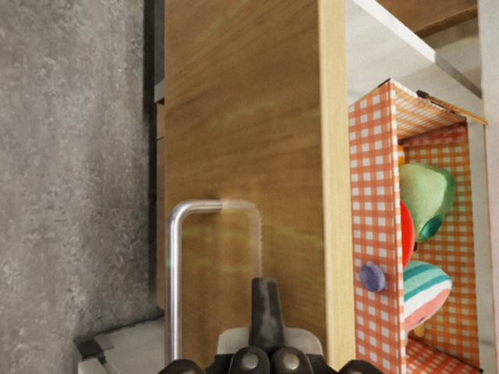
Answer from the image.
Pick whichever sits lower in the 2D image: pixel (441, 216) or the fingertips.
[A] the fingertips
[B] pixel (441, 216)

[A]

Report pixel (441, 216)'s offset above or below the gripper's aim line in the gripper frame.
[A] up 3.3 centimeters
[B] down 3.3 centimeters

[B]

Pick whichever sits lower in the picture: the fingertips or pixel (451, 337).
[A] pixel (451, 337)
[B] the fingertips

[A]

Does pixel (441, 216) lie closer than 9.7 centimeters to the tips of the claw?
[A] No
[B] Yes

[A]

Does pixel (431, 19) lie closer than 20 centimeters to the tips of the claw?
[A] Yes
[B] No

[B]

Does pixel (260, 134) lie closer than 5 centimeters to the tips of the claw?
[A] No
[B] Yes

[A]

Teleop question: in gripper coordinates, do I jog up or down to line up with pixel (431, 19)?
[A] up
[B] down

[A]

